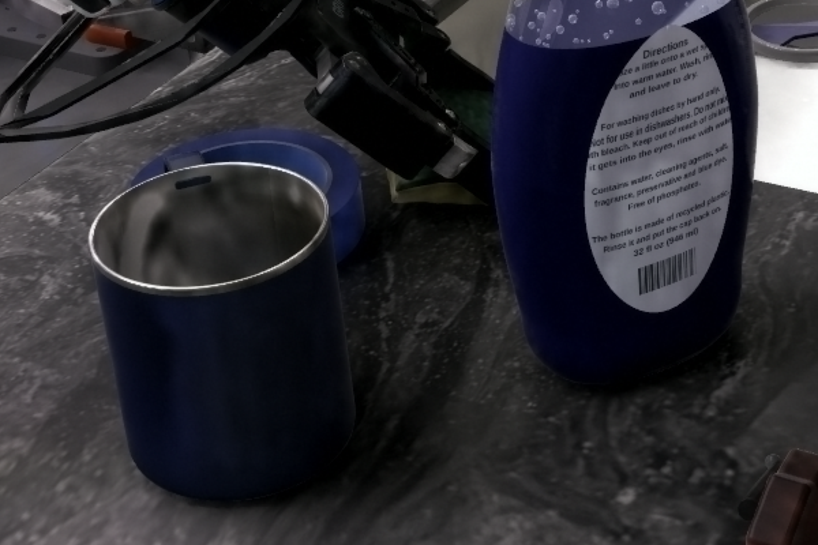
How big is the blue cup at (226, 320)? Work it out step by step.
Physical span ≈ 13.7 cm
Opposite edges: (193, 151), (262, 497)
Span in pixels = √((262 − 193)² + (497 − 151)²) = 353 px
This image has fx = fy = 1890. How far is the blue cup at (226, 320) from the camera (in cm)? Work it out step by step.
Depth = focal length × physical span / span in pixels = 1890 × 13.7 / 353 = 73.4 cm
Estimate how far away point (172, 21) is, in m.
1.156
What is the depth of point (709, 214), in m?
0.719
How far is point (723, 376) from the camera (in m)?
0.739
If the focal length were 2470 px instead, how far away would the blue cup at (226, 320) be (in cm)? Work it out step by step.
Depth = focal length × physical span / span in pixels = 2470 × 13.7 / 353 = 95.9 cm
